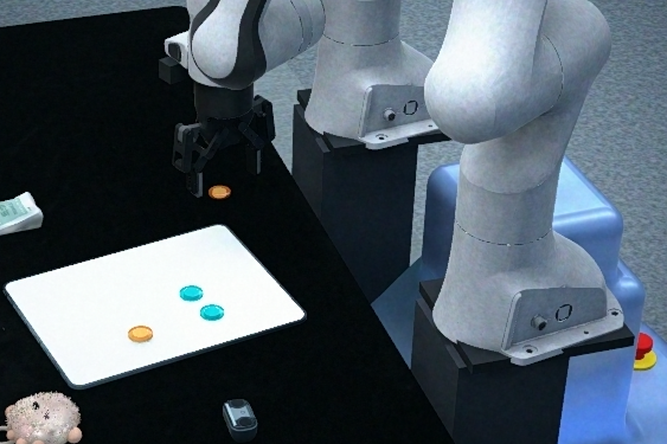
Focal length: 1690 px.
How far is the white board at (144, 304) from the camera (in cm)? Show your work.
Actual span ≈ 30.1 cm
Endpoints: (35, 338), (266, 268)
Span in pixels = sqrt((266 - 35)^2 + (338 - 268)^2) = 241 px
Depth = focal length * actual span / span in pixels = 1690 * 30.1 / 241 = 211.1 cm
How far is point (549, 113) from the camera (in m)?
1.825
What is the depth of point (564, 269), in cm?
192.2
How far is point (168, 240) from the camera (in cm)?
212.0
